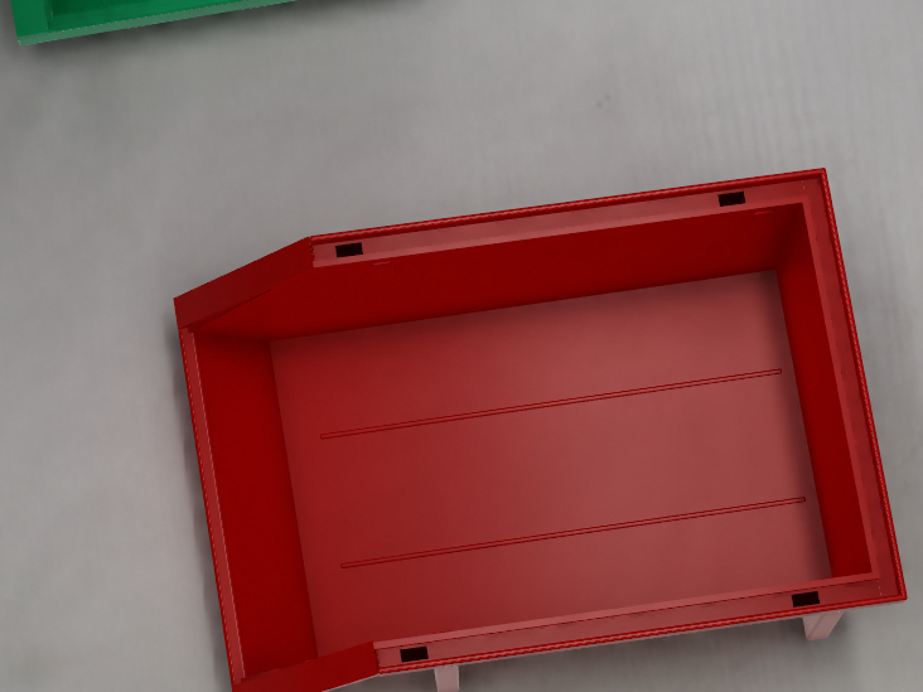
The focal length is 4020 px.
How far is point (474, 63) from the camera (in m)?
1.179
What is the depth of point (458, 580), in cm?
114.2
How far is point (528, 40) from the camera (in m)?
1.180
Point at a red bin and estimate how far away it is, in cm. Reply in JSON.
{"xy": [517, 388], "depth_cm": 115.4}
